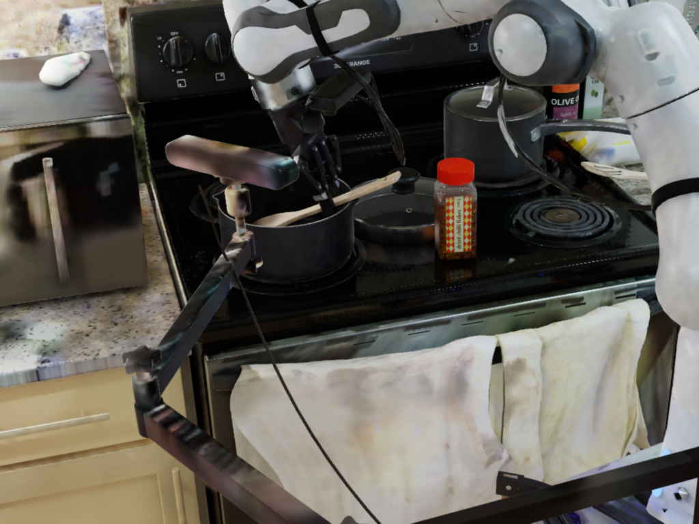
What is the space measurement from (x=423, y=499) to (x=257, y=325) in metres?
0.587

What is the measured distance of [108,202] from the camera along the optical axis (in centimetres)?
169.8

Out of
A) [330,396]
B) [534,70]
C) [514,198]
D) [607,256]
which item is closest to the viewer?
[534,70]

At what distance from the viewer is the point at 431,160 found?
80.69 inches

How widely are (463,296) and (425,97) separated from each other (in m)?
0.604

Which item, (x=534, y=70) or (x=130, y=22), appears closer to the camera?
(x=534, y=70)

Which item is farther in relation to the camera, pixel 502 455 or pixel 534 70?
pixel 502 455

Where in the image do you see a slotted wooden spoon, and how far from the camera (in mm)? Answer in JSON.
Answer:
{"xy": [603, 171], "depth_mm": 1952}

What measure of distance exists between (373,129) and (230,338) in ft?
2.264

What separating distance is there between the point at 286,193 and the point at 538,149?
0.460 m

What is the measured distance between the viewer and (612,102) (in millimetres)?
2342

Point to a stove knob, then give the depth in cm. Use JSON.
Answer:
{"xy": [216, 44], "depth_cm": 193.2}

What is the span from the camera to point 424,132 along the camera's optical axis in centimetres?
213.8

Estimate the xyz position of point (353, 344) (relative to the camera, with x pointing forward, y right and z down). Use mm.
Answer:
(1626, 5, 119)

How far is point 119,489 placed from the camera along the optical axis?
1753mm

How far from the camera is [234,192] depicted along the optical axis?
1264 millimetres

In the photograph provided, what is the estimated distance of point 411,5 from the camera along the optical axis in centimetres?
134.3

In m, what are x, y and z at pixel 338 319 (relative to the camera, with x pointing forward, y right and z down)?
(1.605, -0.015, 0.082)

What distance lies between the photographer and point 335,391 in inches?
62.42
